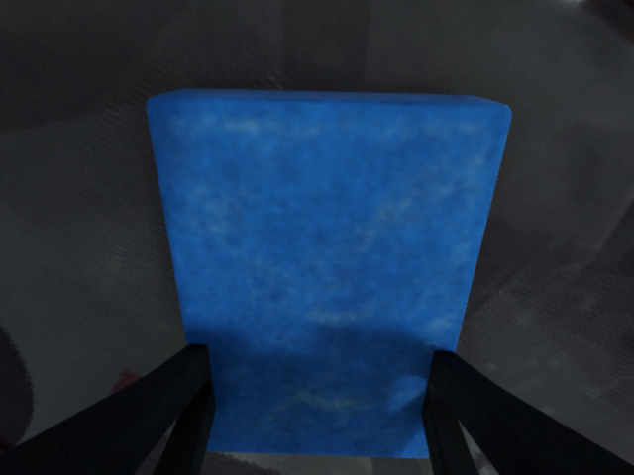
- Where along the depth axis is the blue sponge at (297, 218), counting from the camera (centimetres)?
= 8.3
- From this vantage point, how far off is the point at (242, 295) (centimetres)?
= 9.2
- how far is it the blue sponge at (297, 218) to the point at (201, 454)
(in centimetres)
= 6.9
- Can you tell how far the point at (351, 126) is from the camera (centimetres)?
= 7.4
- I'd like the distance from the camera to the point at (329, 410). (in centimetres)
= 11.0
